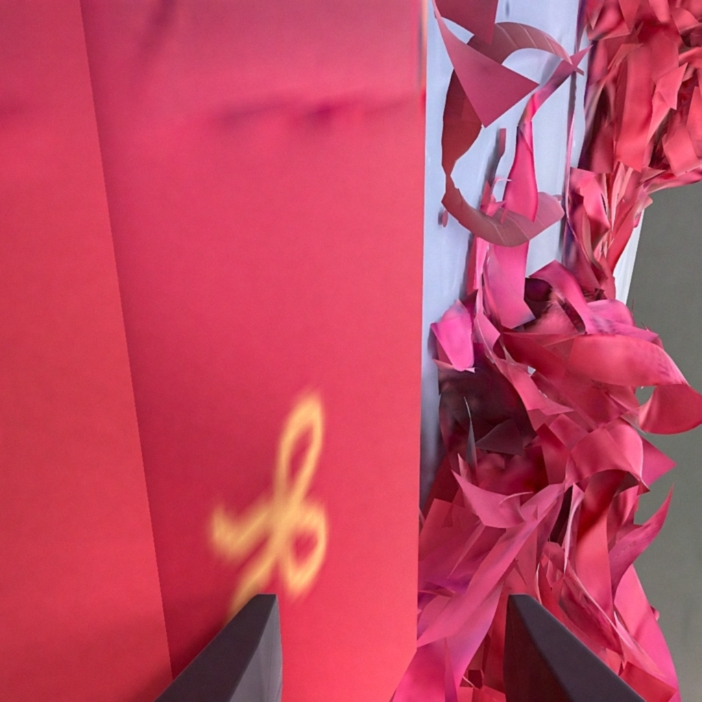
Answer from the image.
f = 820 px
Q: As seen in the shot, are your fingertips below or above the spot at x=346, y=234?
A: below
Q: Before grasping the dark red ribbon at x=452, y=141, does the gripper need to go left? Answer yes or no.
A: no
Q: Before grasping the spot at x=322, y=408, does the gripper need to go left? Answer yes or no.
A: yes
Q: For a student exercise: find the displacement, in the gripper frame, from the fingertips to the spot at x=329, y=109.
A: 0.9 centimeters to the left, then 6.6 centimeters up, then 2.3 centimeters forward
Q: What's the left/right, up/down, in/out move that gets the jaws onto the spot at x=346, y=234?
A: 0.7 centimeters to the left, then 4.8 centimeters up, then 2.7 centimeters forward
